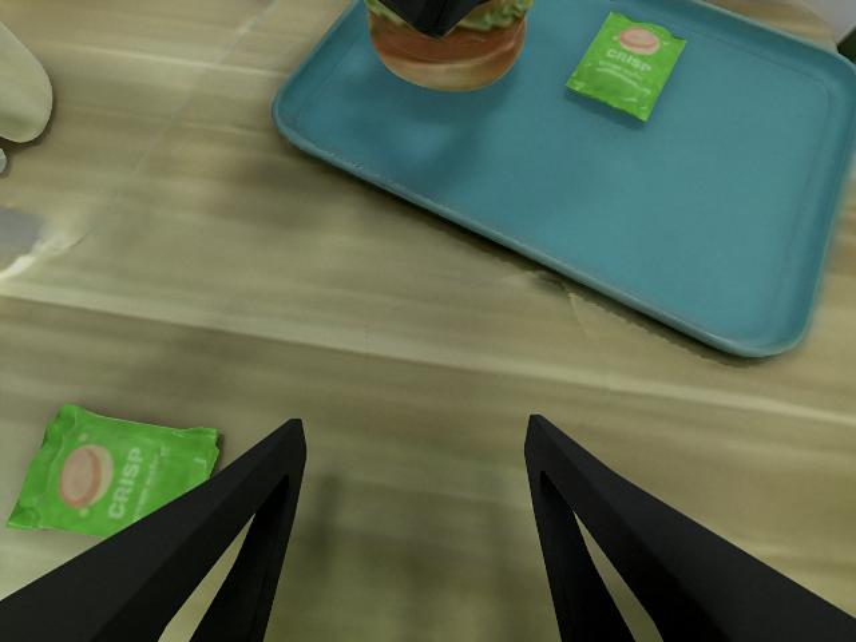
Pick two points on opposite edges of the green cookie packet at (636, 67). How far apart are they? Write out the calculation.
Actual span ≈ 4.8 cm
Edge pixels: (591, 45), (664, 82)
Span in the image = √((664 - 591)² + (82 - 45)²) = 82 px
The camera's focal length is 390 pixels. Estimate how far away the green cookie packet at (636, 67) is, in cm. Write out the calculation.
Depth = focal length × actual span / span in the image = 390 × 4.8 / 82 = 22.8 cm
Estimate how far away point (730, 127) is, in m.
0.24
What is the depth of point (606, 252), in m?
0.21
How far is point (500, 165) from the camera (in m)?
0.23
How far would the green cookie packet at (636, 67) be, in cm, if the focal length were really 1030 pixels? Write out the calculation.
Depth = focal length × actual span / span in the image = 1030 × 4.8 / 82 = 60.3 cm
